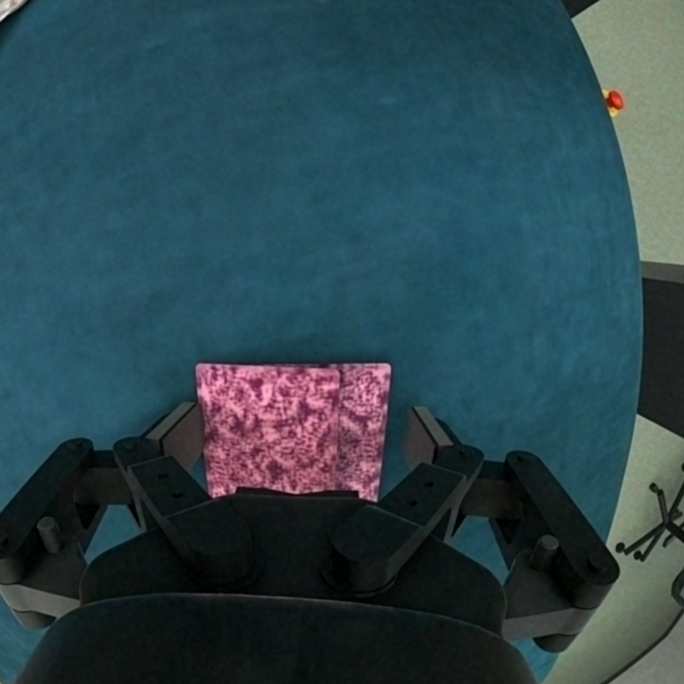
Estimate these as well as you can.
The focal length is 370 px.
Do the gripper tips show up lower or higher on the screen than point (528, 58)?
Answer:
lower
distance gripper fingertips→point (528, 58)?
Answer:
approx. 21.4 cm
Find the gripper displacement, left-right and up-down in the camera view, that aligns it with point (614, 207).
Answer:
right 17.1 cm; up 10.9 cm
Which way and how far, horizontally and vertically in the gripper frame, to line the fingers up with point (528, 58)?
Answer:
right 11.4 cm; up 18.1 cm
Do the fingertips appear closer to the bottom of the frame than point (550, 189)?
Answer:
yes
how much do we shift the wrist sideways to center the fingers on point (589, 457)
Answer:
right 18.0 cm
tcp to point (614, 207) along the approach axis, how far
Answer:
approx. 1.7 cm
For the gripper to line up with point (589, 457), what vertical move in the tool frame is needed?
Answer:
down 4.1 cm
